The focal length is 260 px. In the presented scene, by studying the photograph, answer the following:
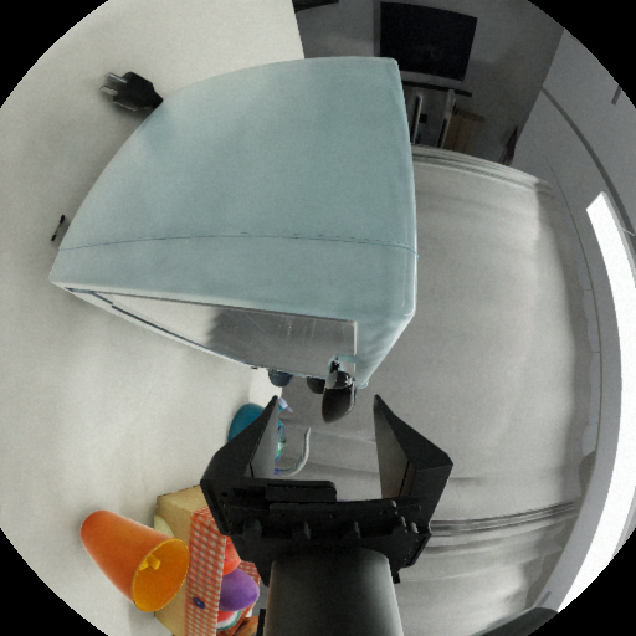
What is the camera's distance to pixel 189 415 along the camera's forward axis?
0.282 metres

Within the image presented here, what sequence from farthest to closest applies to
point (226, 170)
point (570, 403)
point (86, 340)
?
point (570, 403) → point (86, 340) → point (226, 170)

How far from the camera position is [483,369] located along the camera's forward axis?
41.16 inches

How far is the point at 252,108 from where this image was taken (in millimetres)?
95

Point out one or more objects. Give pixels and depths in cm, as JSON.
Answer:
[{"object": "light blue toaster oven", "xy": [299, 204], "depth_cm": 6.9}, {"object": "orange cup", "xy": [129, 545], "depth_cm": 10.0}]

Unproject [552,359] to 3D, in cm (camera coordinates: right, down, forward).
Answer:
(120.1, 21.3, 95.6)

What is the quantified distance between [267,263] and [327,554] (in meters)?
0.112

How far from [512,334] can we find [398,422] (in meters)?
1.272

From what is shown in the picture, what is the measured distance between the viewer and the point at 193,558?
0.166 meters

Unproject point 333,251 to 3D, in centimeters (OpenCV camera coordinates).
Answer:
(0.4, -1.6, 6.2)

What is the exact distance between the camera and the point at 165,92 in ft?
0.497

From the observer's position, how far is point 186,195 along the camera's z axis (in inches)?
3.08

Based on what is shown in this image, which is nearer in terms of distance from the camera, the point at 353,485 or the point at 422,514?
the point at 422,514

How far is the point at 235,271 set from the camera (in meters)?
0.065

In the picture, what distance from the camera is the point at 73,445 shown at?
0.394 feet

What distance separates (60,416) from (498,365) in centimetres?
140.1

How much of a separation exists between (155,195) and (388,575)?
0.186 m
